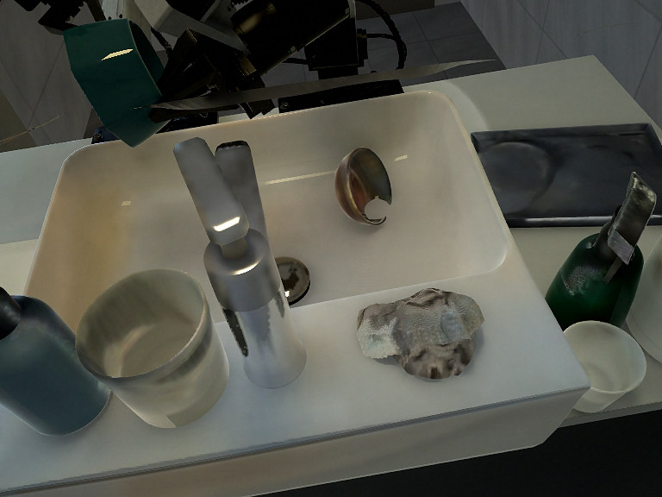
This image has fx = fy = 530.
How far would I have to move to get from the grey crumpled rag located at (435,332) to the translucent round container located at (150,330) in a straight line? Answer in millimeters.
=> ~232 millimeters
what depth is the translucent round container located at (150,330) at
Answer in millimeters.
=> ~438 millimeters
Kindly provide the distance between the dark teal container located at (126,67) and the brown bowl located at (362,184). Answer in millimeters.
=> ~322 millimeters
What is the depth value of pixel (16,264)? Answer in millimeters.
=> ~705 millimeters
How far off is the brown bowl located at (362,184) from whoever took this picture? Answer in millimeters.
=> ~676 millimeters
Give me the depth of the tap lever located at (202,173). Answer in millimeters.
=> ~340 millimeters
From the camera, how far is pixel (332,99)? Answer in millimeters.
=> ~809 millimeters
